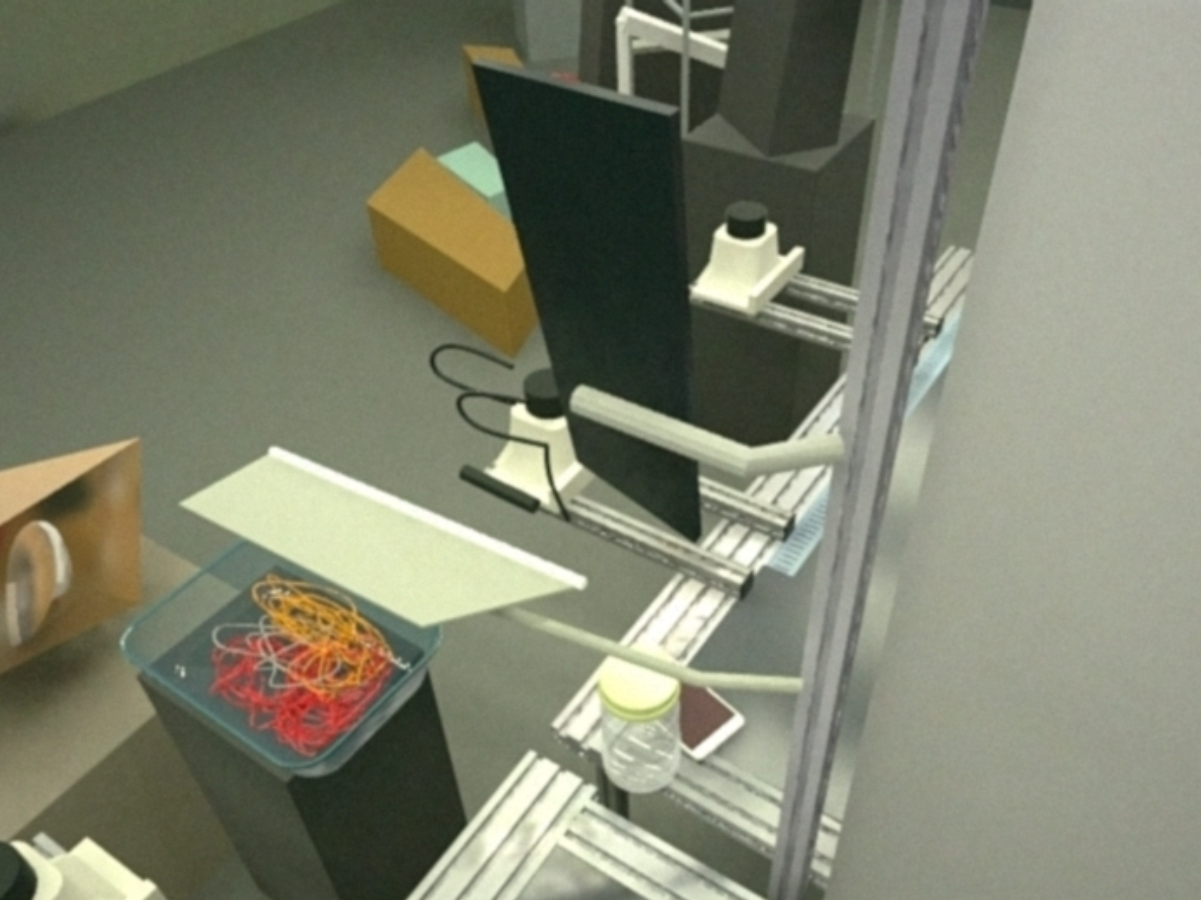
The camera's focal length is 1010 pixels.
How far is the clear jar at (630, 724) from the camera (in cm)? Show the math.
True size ≈ 7.7 cm
Opposite edges: (601, 725), (679, 723)
Apparent size = sqrt((679 - 601)^2 + (725 - 723)^2) = 78 px
Distance from the camera = focal length * true size / apparent size = 1010 * 7.7 / 78 = 99.7 cm
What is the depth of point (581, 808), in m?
1.05
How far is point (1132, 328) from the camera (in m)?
0.51
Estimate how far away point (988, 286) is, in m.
0.54
